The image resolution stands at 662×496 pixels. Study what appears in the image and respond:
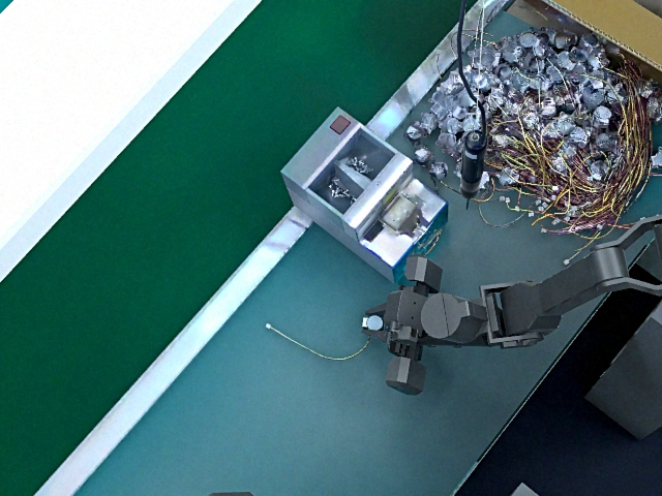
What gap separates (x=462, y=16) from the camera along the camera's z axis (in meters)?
1.137

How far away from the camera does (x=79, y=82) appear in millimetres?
751

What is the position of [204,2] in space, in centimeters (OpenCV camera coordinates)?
(-9.1, -17.6, 76.0)

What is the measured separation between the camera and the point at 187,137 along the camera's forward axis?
64.79 inches

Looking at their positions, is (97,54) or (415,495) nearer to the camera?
(97,54)

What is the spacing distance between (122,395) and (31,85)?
33.56 inches

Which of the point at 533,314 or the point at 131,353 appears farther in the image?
the point at 131,353

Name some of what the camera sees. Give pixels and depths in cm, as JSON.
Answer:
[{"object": "screw feeder machine", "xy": [382, 184], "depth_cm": 143.3}]

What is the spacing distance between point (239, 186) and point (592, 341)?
97.1cm

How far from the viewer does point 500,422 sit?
147.3 centimetres

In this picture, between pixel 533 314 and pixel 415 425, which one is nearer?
pixel 533 314

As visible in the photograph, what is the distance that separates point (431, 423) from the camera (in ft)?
4.861

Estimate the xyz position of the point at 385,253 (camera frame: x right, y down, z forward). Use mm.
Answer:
(75, 8, 1464)

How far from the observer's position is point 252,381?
1.525 m

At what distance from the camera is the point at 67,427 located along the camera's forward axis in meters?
1.530

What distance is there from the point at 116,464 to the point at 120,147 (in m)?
0.848

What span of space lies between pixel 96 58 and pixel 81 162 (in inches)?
3.08

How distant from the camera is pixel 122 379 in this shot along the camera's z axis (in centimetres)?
154.3
